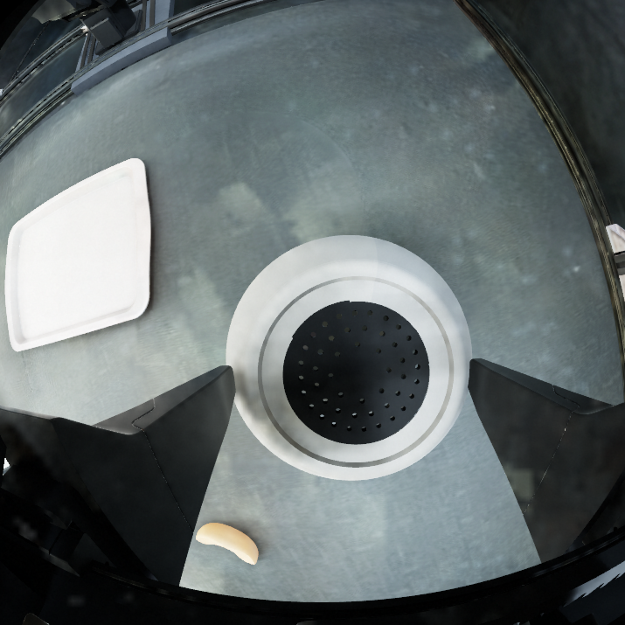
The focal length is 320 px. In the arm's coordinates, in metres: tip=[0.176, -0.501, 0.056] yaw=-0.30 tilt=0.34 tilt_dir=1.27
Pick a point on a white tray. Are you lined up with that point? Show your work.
White tray: pixel (90, 254)
Going straight down, the gripper lands at: (340, 349)
Offset right in the picture ~ -0.230 m
Offset up in the picture ~ 0.090 m
Picture right, in the arm's axes = (cos(yaw), sin(yaw)) = (cos(-0.30), sin(-0.30)) = (0.955, -0.296)
Picture up, in the arm's axes = (-sin(yaw), cos(yaw)) = (0.296, 0.955)
Move = offset right * picture right + offset up * picture up = -0.230 * (0.955, -0.296) + 0.090 * (0.296, 0.955) = (-0.193, 0.154) m
Target = tip + move = (0.176, -0.501) + (-0.193, 0.154) = (-0.017, -0.347) m
Length of the move = sqrt((-0.193)**2 + 0.154**2) = 0.247 m
Lined up (within 0.02 m)? 0.247 >= 0.02, so no
